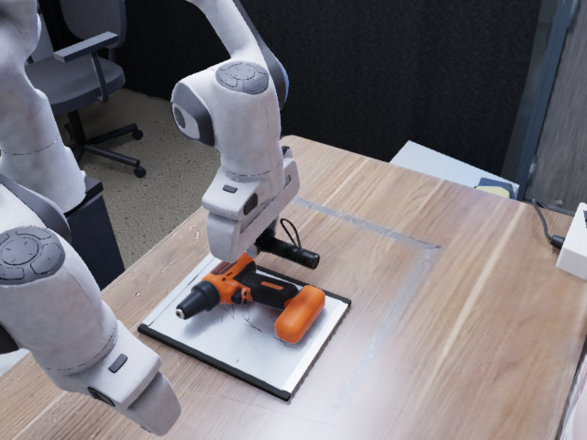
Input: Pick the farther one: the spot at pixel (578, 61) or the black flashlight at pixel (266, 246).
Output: spot at pixel (578, 61)
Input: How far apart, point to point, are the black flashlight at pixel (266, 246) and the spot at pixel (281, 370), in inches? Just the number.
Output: 7.4
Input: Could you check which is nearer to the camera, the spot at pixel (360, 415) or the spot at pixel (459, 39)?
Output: spot at pixel (360, 415)
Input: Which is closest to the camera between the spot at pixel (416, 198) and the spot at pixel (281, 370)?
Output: spot at pixel (281, 370)
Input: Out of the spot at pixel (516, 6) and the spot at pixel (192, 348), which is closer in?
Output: spot at pixel (192, 348)
